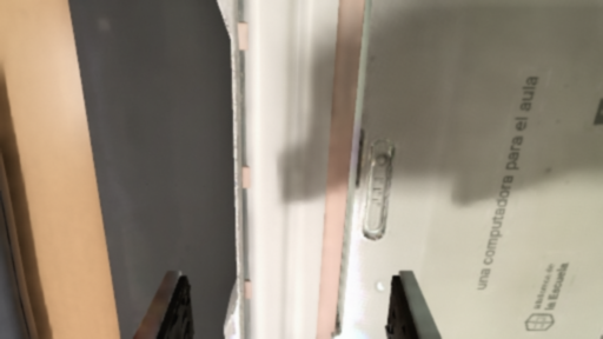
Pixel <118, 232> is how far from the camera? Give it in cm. 23.8
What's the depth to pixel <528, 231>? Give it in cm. 20.7
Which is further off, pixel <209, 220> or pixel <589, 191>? pixel <209, 220>
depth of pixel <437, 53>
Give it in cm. 17.2
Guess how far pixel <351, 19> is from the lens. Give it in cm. 16.8
